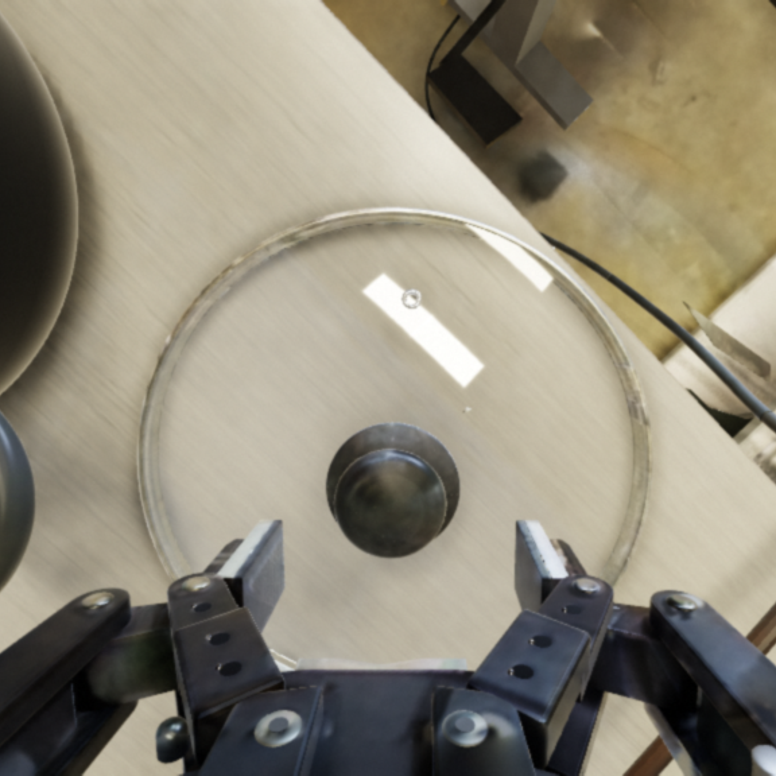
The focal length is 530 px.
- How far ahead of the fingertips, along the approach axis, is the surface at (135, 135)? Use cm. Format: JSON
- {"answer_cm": 9.7}
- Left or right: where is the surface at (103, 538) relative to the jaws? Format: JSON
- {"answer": "left"}
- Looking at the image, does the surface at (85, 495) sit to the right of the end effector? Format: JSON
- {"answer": false}
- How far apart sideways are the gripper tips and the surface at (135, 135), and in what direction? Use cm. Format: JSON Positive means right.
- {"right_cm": -12.5}
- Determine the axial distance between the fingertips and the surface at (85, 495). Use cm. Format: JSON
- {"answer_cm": 9.7}
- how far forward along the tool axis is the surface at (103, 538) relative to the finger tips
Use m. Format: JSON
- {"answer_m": 0.097}
